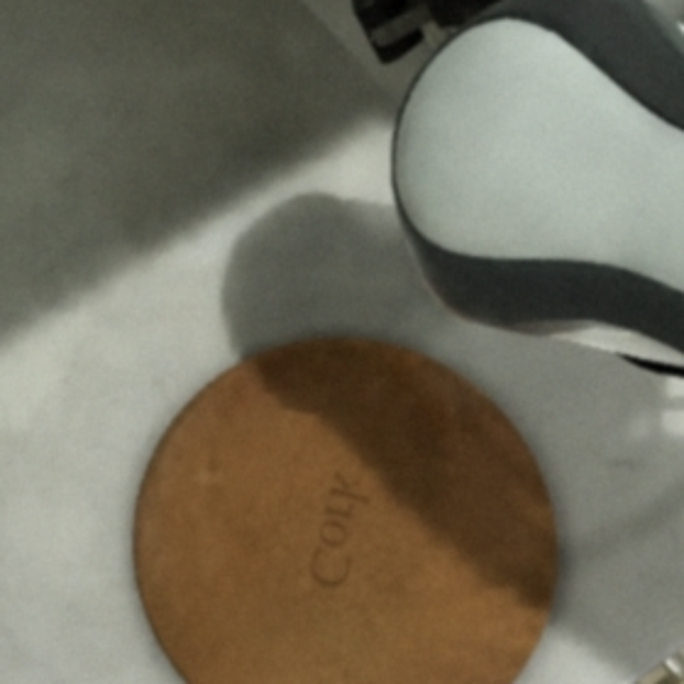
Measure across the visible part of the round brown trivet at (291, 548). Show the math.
Real size: about 18.4 cm
Opposite edges: (132, 548), (556, 548)
Size in the image = 556 - 132 = 424 px
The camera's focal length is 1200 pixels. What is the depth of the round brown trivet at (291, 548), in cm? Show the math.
Depth = focal length * real size / size in the image = 1200 * 18.4 / 424 = 52.1 cm
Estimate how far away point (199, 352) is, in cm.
58.7
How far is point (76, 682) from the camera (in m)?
0.516
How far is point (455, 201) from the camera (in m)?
0.317
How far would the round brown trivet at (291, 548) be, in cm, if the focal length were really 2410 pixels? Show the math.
Depth = focal length * real size / size in the image = 2410 * 18.4 / 424 = 104.6 cm
